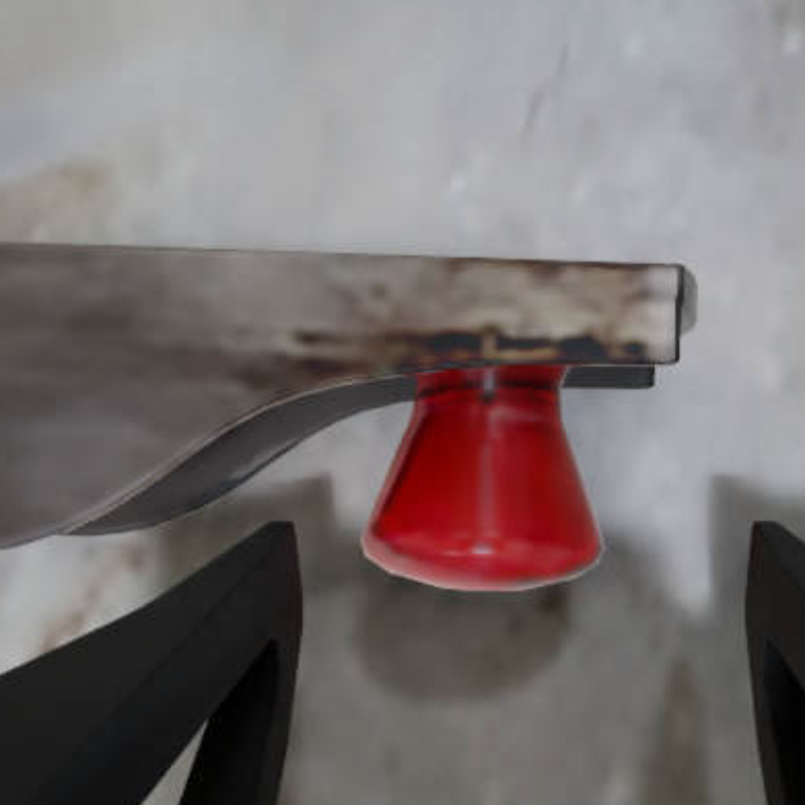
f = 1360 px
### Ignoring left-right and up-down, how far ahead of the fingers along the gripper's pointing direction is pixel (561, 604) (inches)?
Only counting the approach direction, pixel (561, 604) is forward of the fingertip plane by 0.9in.

